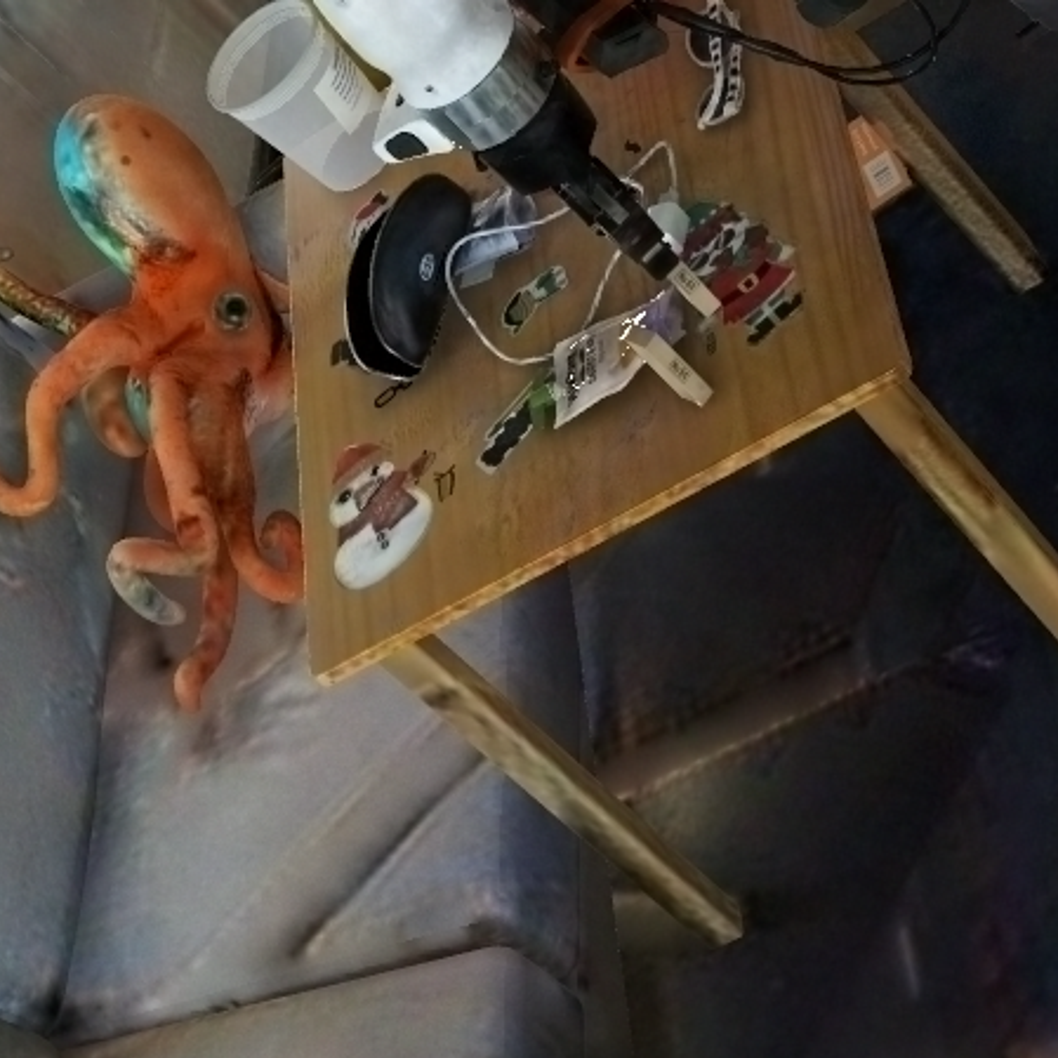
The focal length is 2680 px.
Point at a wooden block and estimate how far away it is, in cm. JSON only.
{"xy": [684, 375], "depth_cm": 186.4}
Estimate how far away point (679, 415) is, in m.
1.893
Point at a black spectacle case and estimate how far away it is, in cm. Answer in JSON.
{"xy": [413, 300], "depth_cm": 206.5}
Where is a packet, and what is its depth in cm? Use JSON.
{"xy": [592, 359], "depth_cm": 195.5}
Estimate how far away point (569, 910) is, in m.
2.687
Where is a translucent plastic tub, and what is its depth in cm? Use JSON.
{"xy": [274, 69], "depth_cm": 230.6}
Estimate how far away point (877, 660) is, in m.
2.378
